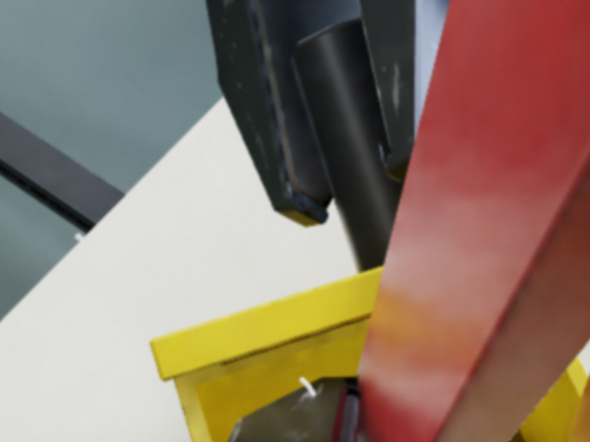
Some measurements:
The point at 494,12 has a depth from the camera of 4 centimeters.
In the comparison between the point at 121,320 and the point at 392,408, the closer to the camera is the point at 392,408.
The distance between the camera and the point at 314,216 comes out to 13 centimeters.
